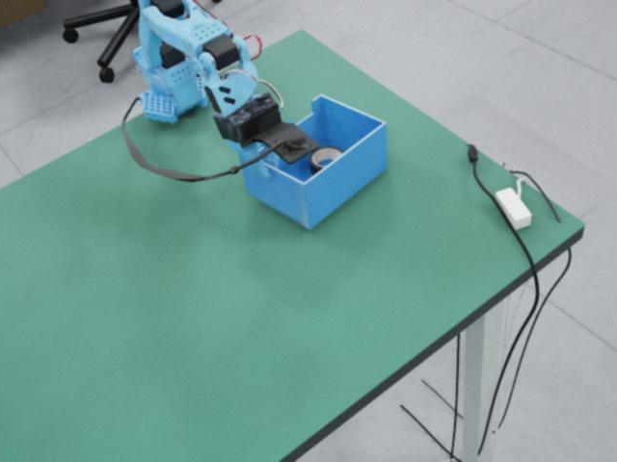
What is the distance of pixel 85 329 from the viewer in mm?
890

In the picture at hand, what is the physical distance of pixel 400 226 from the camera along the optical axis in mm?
926

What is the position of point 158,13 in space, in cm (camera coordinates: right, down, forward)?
(-18.6, -27.0, 89.1)

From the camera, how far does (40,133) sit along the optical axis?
2457 millimetres

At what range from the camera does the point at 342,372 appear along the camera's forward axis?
794 mm

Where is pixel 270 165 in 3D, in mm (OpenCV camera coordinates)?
(-49, -84, 914)

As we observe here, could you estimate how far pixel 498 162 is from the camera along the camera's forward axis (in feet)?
6.685

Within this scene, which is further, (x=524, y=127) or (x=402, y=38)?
(x=402, y=38)

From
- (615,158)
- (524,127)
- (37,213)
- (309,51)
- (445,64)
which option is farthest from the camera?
(445,64)

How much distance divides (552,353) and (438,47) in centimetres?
125.3

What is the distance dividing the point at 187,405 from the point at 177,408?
11mm

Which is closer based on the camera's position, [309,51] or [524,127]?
[309,51]

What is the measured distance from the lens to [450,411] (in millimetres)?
1548

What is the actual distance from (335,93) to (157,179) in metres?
0.310

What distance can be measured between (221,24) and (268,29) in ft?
6.276

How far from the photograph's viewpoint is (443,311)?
82.8 centimetres

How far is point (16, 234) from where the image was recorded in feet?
3.363
